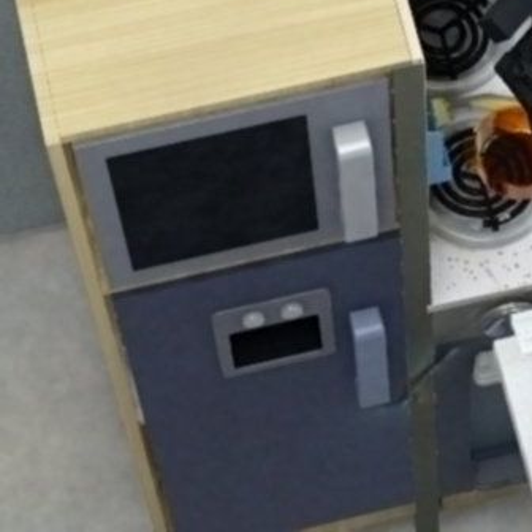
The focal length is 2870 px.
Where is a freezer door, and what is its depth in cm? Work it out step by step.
Pixel: (333, 151)
Opposite edges: (90, 218), (391, 152)
Apparent size = √((391 - 90)² + (218 - 152)²) = 308 px
Actual size ≈ 25.0 cm
Depth = focal length · actual size / apparent size = 2870 · 25.0 / 308 = 233.0 cm
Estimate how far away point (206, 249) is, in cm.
242.5
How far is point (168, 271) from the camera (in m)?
2.44
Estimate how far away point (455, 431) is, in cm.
292.2
